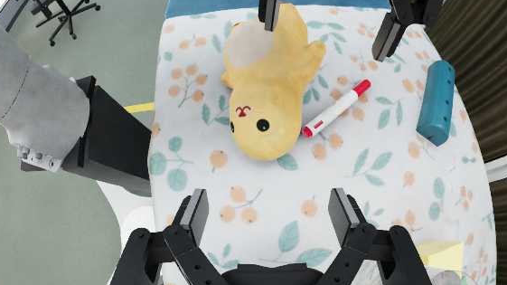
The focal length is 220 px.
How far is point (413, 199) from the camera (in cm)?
25.7
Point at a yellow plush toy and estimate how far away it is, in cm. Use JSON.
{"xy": [267, 77], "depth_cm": 22.3}
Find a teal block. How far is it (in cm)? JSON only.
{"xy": [436, 128], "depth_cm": 26.3}
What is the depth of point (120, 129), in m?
0.392
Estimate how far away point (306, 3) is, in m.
0.405
